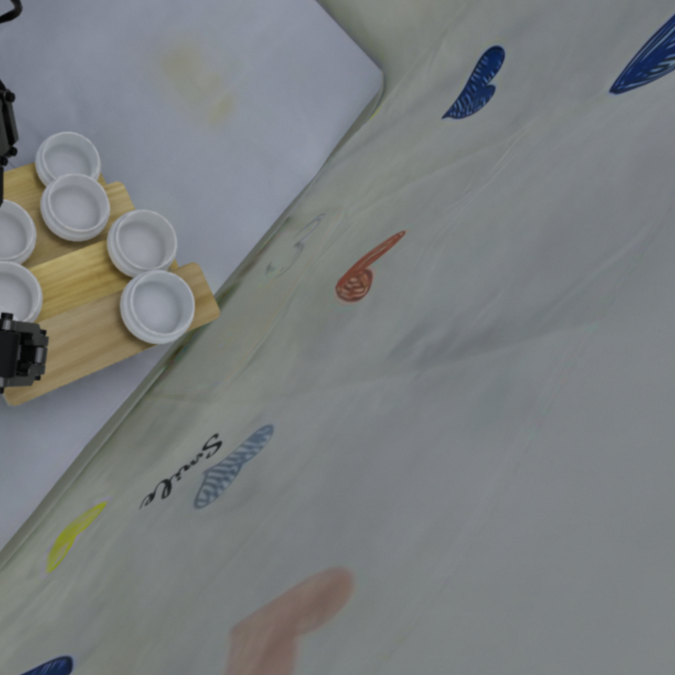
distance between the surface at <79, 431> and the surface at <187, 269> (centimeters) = 23.6
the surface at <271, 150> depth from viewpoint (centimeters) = 102.9
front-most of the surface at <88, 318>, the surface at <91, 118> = surface at <88, 318>
